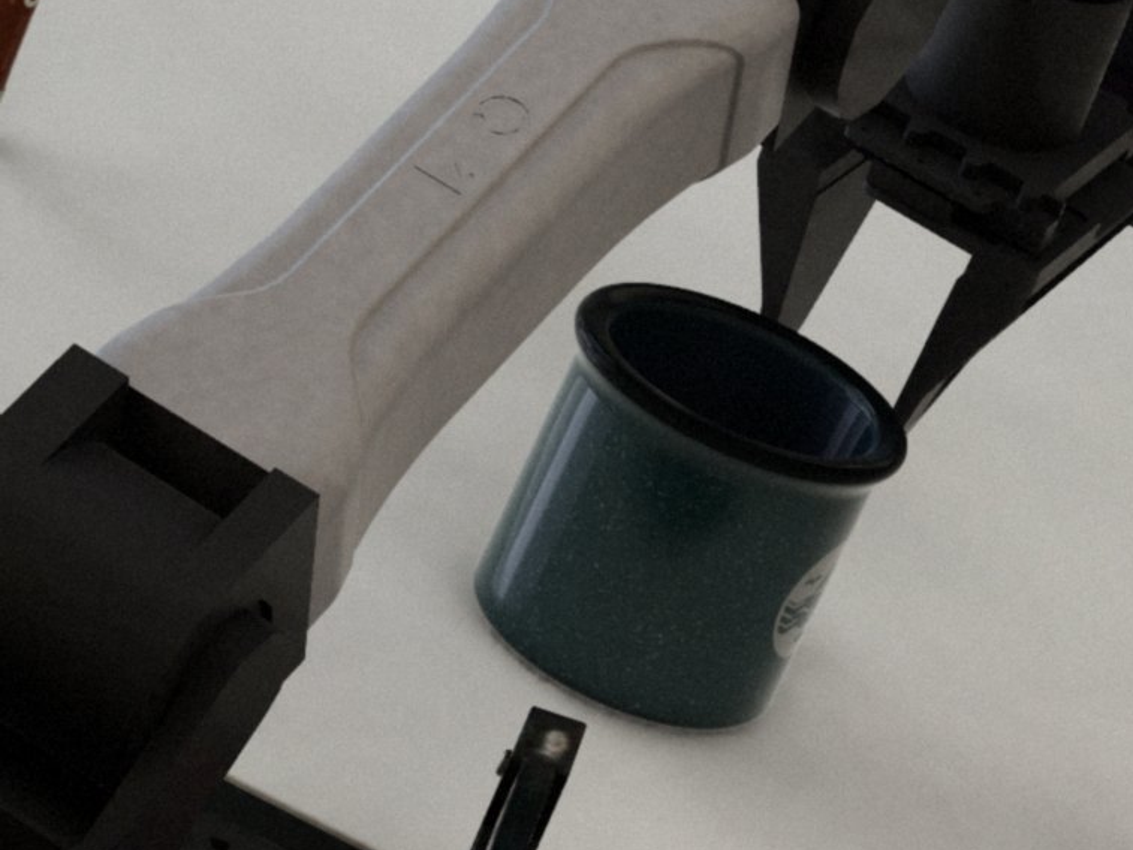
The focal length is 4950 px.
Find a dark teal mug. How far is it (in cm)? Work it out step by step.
Position in the image: (627, 539)
Edges: (535, 437), (829, 583)
Span in the image = sqrt((829 - 535)^2 + (583 - 437)^2) = 328 px
Physical span: about 9.5 cm
Depth = focal length * physical span / span in the image = 4950 * 9.5 / 328 = 143.4 cm
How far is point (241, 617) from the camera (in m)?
1.056
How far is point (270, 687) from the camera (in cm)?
107.2
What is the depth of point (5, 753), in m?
1.074
